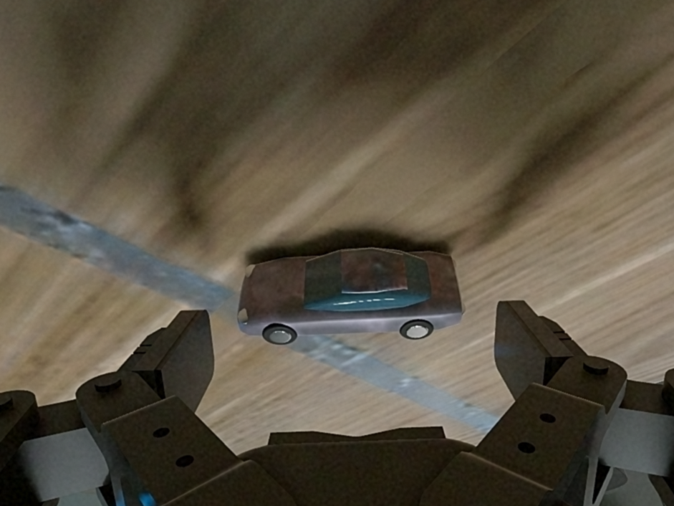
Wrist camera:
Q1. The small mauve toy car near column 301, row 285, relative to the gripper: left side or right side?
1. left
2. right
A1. 1

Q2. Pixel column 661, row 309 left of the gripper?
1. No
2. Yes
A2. 1

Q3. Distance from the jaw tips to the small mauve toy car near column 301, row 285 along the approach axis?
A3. 0.007 m

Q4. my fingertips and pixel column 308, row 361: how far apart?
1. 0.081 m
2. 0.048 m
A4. 1

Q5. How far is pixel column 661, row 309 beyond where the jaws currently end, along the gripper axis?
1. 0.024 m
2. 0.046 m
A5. 2

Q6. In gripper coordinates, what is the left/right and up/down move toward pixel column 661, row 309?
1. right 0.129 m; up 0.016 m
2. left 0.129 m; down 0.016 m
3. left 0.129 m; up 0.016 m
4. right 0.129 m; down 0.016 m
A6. 4

